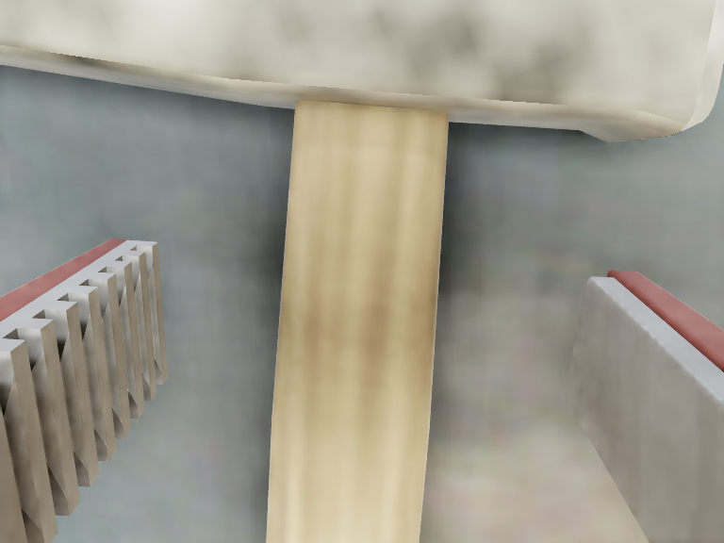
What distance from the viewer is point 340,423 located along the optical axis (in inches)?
3.16

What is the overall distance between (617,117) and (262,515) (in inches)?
3.63

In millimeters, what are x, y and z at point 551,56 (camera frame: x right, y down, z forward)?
(22, -25, 65)

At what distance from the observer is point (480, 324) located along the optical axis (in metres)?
0.099

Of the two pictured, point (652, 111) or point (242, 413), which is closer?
point (652, 111)

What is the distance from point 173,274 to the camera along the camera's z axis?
99 millimetres

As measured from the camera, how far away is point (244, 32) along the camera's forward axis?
0.214 ft

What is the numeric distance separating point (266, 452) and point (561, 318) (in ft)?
0.198

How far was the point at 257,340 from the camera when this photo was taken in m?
0.101

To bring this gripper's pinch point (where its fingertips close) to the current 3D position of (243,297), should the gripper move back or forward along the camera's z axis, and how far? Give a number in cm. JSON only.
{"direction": "forward", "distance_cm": 2.5}

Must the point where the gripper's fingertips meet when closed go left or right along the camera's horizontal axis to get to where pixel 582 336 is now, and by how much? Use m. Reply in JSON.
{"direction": "right", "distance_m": 0.028}

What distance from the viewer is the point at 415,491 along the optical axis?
3.31 inches

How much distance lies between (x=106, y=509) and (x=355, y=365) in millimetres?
65

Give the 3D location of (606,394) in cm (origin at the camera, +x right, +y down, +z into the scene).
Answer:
(2.8, 1.4, 6.4)

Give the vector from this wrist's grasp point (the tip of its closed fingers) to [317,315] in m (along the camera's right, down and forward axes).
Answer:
(-0.007, -0.001, 0.003)

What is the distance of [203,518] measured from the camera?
0.107 metres

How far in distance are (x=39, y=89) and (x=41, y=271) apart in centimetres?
3.2

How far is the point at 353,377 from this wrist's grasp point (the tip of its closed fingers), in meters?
0.010

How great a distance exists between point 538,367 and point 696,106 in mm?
52

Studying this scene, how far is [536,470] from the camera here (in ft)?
0.339

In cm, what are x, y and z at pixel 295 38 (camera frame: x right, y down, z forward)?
(-0.8, -2.8, 6.5)

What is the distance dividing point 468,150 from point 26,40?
0.066m

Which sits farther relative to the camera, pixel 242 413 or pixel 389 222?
pixel 242 413

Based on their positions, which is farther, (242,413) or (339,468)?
(242,413)

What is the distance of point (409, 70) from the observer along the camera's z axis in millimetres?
65
